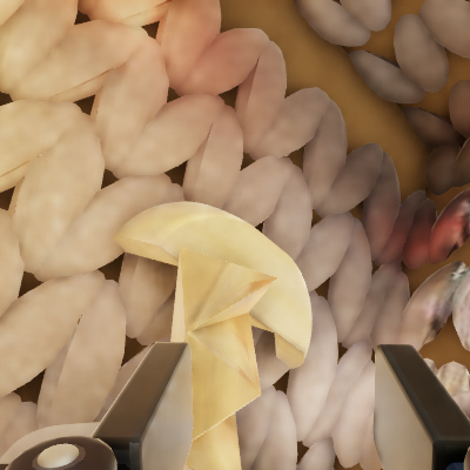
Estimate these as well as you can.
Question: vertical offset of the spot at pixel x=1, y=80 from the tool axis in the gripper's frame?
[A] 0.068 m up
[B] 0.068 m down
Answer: A

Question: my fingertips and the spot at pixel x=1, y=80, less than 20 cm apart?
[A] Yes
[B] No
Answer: A

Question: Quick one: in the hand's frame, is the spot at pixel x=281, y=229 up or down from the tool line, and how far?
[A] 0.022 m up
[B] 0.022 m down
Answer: A

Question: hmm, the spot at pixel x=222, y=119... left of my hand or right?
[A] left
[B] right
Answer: A

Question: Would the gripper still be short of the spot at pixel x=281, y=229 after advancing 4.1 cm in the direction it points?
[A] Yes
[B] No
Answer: A

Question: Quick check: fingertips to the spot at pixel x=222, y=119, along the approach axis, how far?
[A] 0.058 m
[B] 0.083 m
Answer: B

